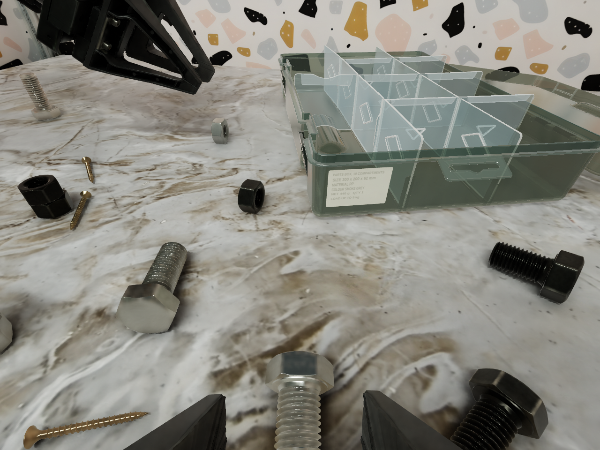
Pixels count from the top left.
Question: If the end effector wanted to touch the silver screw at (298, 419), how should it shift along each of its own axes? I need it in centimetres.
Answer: Right 0.2 centimetres, down 2.0 centimetres and forward 2.4 centimetres.

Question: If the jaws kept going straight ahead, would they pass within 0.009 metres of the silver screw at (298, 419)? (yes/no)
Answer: No.

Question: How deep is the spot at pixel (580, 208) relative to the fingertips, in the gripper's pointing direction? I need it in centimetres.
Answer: Approx. 15.9 centimetres.

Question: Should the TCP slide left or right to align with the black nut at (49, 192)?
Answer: Left.

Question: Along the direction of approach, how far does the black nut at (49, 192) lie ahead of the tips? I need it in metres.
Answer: Approx. 0.137 metres.

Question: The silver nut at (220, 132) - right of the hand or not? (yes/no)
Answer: No.

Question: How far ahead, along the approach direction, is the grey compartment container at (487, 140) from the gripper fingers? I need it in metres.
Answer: Approx. 0.155 metres.

